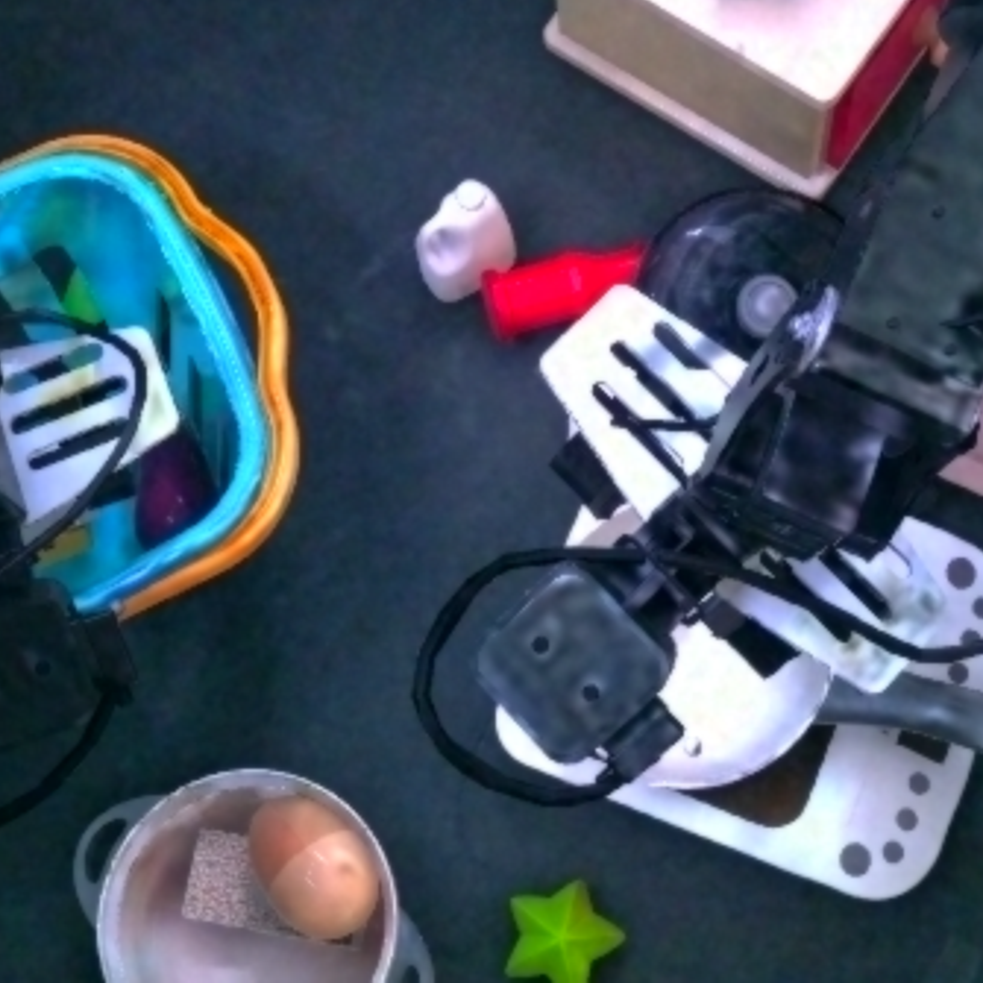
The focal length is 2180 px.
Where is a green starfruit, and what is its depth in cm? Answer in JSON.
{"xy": [561, 946], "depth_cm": 83.4}
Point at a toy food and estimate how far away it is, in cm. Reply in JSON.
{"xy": [306, 823], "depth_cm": 83.4}
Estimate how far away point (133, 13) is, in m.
1.020
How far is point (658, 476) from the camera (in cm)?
68.2
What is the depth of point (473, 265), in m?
0.935
